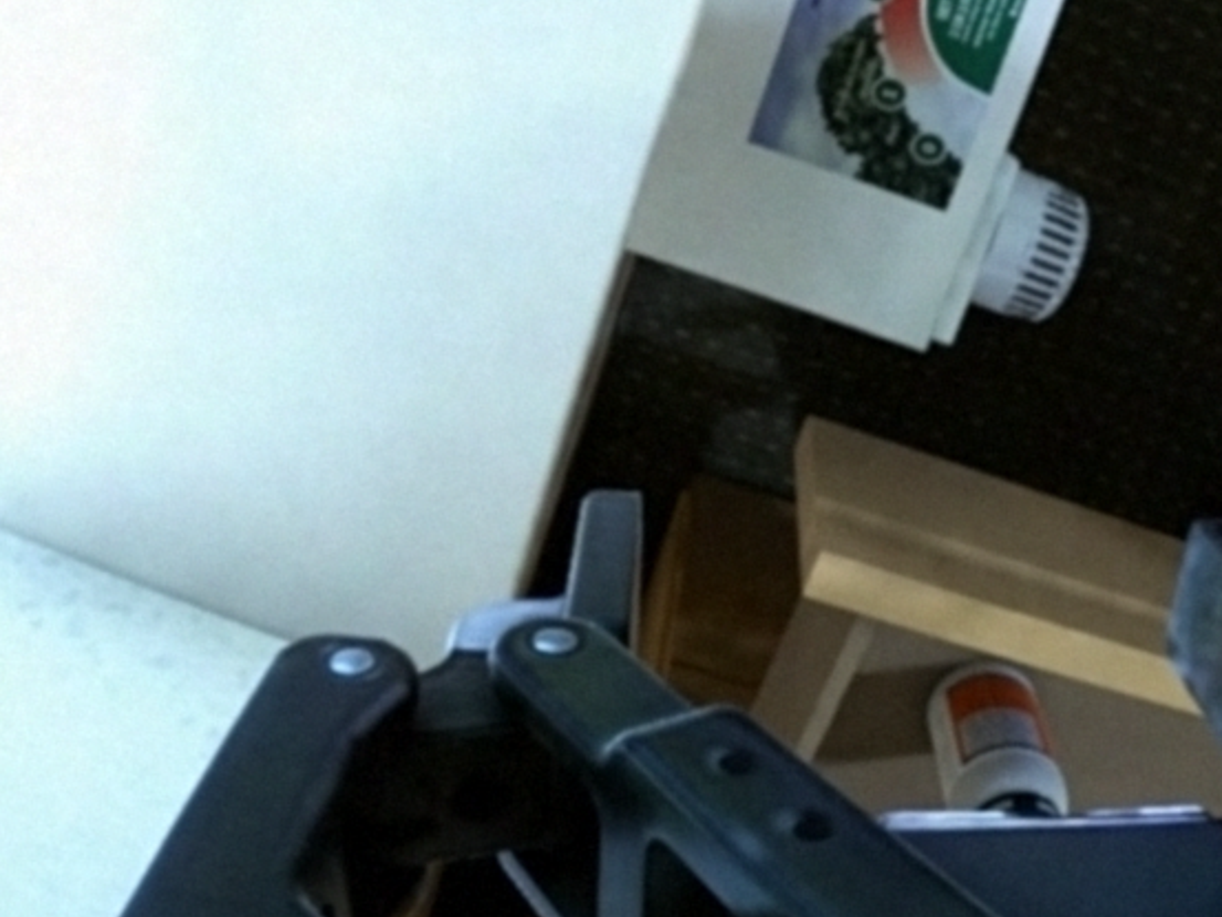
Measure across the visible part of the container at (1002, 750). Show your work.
Actual size ≈ 4.8 cm
Edge pixels: (937, 755), (1047, 733)
Apparent size = √((1047 − 937)² + (755 − 733)²) = 112 px
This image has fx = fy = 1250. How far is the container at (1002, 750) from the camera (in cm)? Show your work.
Depth = focal length × actual size ÷ apparent size = 1250 × 4.8 ÷ 112 = 53.6 cm
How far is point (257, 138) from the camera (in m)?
0.270
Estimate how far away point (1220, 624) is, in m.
0.147
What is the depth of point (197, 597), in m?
0.316
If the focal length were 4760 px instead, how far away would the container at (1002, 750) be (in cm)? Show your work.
Depth = focal length × actual size ÷ apparent size = 4760 × 4.8 ÷ 112 = 204.0 cm
